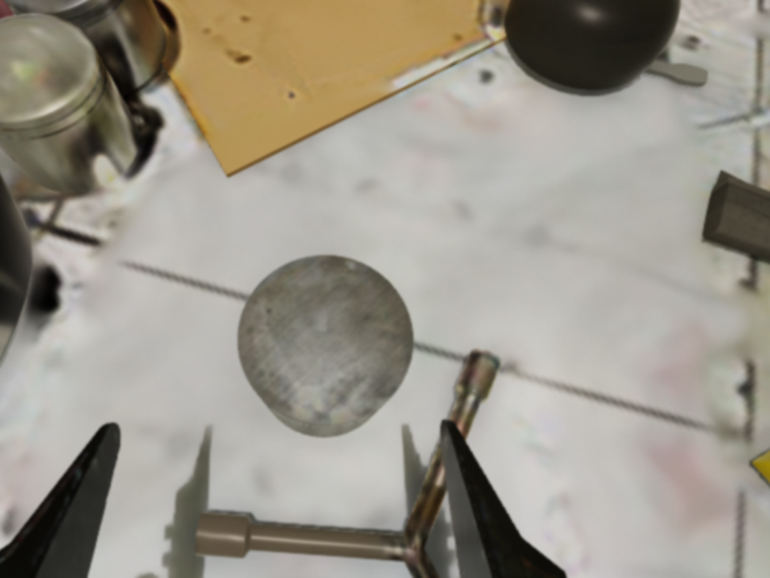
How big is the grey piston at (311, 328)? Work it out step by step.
True size ≈ 5.4 cm
Opposite edges: (262, 279), (386, 403)
Apparent size = √((386 - 262)² + (403 - 279)²) = 175 px
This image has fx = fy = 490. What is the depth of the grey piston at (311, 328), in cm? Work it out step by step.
Depth = focal length · true size / apparent size = 490 · 5.4 / 175 = 15.1 cm
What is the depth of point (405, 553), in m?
0.169
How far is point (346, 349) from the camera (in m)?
0.145
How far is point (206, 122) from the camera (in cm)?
23.7
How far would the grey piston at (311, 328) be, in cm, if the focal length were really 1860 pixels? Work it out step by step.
Depth = focal length · true size / apparent size = 1860 · 5.4 / 175 = 57.4 cm
